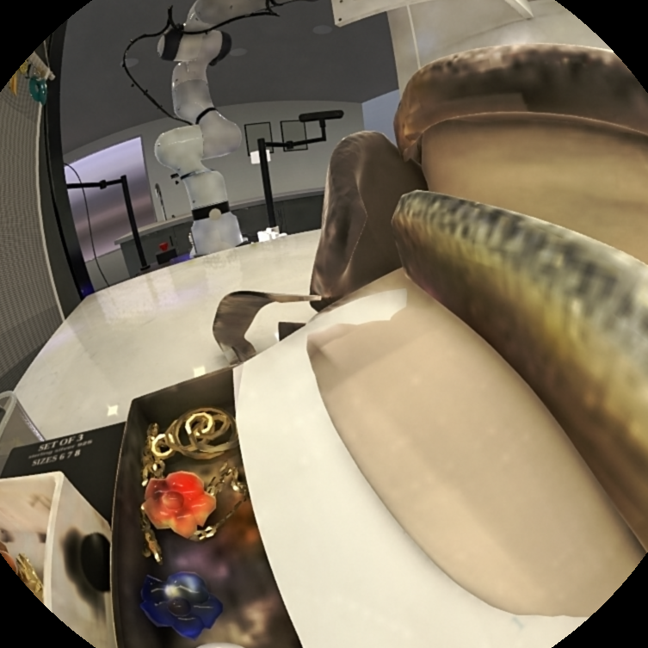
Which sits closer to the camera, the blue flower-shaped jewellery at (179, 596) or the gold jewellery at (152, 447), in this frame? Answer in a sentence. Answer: Looking at the blue flower-shaped jewellery at (179, 596) and the gold jewellery at (152, 447), the camera sits closer to the blue flower-shaped jewellery.
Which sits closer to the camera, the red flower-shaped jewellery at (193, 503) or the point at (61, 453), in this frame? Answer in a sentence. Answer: Looking at the red flower-shaped jewellery at (193, 503) and the point at (61, 453), the camera sits closer to the red flower-shaped jewellery at (193, 503).
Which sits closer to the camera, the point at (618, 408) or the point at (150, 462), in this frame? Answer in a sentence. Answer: Looking at the point at (618, 408) and the point at (150, 462), the camera sits closer to the point at (618, 408).
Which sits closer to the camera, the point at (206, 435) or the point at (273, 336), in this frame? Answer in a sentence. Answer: Looking at the point at (206, 435) and the point at (273, 336), the camera sits closer to the point at (206, 435).
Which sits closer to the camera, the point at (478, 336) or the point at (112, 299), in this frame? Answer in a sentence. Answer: Looking at the point at (478, 336) and the point at (112, 299), the camera sits closer to the point at (478, 336).
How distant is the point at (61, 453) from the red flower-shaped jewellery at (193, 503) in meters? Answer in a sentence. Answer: In the real scene, the red flower-shaped jewellery at (193, 503) and the point at (61, 453) are separated by 0.093 m, point to point.
